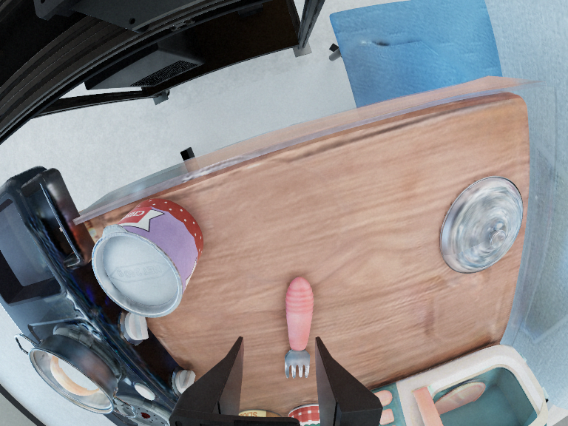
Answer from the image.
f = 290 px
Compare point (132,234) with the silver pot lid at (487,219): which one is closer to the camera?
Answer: Point (132,234) is closer to the camera.
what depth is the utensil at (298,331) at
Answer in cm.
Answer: Looks like 23.5 cm.
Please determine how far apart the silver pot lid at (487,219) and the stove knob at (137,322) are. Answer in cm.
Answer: That's roughly 31.1 cm.
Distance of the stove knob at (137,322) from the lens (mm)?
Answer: Its depth is about 231 mm.
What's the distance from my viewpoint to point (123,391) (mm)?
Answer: 255 mm from the camera.
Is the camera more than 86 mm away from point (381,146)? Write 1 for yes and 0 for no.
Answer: 1
